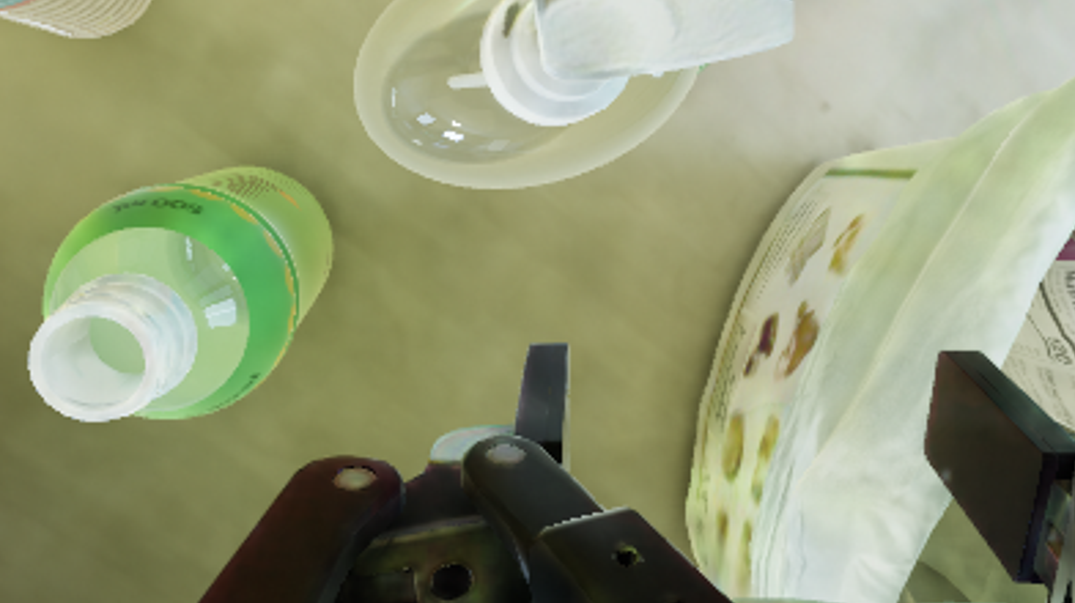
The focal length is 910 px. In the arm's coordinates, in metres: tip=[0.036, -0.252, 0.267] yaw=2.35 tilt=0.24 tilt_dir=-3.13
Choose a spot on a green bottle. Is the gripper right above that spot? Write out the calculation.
Green bottle: pixel (160, 333)
Spot straight below the gripper: (546, 235)
Gap right in the image ≈ -0.115 m
Gap up in the image ≈ 0.000 m
Image right, in the arm's axes = (cos(yaw), sin(yaw)) = (cos(2.35), sin(2.35)) = (-0.703, 0.711)
Image up, in the arm's axes = (-sin(yaw), cos(yaw)) = (-0.711, -0.703)
Move = gap right × image right + gap up × image up = -0.115 × (-0.703, 0.711) + 0.000 × (-0.711, -0.703) = (0.081, -0.082) m
Goal = tip + move = (0.036, -0.252) + (0.081, -0.082) = (0.117, -0.334) m
Length of the move = √(0.081² + (-0.082)²) = 0.115 m
Lined up (within 0.02 m)? 0.115 ≥ 0.02, so no
